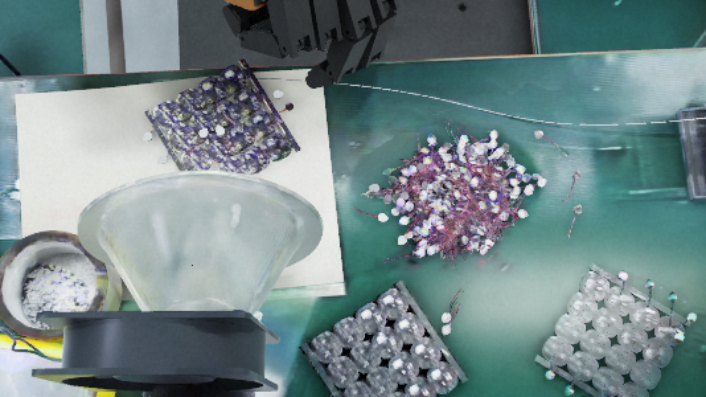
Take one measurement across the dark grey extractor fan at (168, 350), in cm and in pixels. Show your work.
True size ≈ 12.5 cm
Edges: (62, 350), (265, 350)
Size in the image = 265 − 62 = 203 px
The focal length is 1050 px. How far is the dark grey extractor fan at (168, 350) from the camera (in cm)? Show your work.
Distance = focal length × true size ÷ size in the image = 1050 × 12.5 ÷ 203 = 64.7 cm
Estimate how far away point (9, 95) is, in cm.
97.1
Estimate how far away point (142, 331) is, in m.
0.624
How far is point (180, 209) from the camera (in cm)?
78.5
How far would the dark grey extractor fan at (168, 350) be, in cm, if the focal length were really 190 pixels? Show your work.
Distance = focal length × true size ÷ size in the image = 190 × 12.5 ÷ 203 = 11.7 cm
